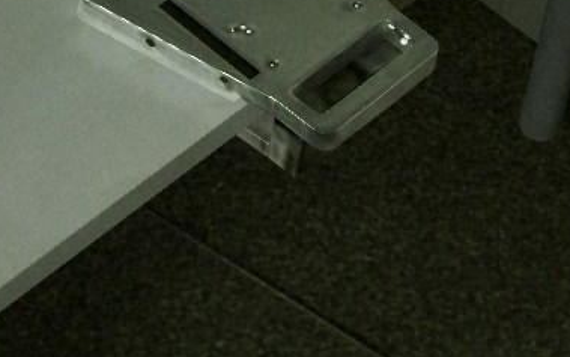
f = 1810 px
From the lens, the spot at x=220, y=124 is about 4 ft away.
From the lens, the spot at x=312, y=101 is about 4 ft away.
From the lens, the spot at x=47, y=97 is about 4 ft away.
